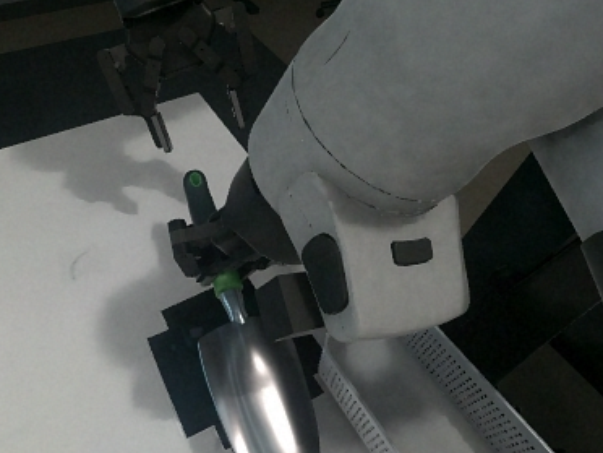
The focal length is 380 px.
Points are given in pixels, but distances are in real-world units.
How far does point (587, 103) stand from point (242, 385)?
0.812ft

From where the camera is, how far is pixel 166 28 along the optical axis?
0.31 m

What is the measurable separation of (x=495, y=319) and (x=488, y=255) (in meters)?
0.29

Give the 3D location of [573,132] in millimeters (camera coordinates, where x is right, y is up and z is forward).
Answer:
(93, 33, 161)

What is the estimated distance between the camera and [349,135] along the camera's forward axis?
13.7 centimetres

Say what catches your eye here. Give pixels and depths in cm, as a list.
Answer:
- garden trowel (274,403): 27.7 cm

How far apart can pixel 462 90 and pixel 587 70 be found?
0.97 inches

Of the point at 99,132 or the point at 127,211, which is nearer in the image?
the point at 127,211

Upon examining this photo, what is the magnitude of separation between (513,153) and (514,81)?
202.1cm

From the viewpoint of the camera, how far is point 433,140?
131 millimetres

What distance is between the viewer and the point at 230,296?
0.31 m

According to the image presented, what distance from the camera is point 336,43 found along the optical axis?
0.440 ft

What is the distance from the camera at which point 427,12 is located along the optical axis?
105 mm

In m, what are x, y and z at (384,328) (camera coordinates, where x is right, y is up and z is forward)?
(0.029, -0.039, 0.155)

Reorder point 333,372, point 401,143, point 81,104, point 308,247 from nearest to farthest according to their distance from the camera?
point 401,143
point 308,247
point 333,372
point 81,104

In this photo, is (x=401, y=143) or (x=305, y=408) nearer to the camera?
(x=401, y=143)

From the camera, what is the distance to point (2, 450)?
0.28 metres

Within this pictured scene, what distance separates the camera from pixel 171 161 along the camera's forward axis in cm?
53.0
